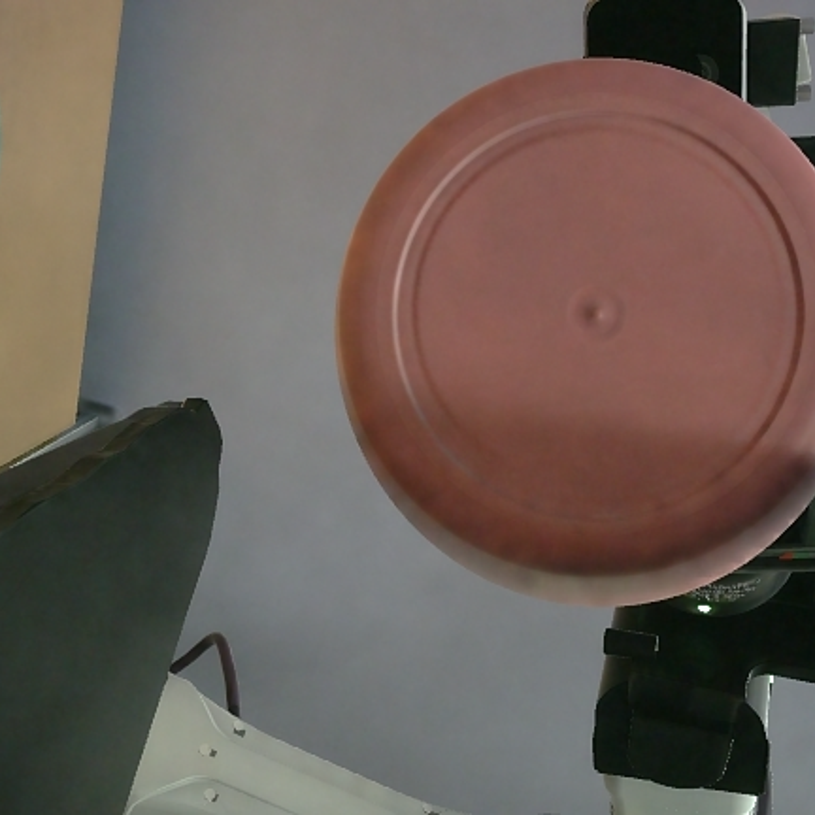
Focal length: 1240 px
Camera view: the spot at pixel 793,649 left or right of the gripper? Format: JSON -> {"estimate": "right"}
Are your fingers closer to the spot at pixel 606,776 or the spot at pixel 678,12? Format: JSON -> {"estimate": "spot at pixel 678,12"}
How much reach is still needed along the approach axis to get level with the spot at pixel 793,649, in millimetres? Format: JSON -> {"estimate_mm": 81}
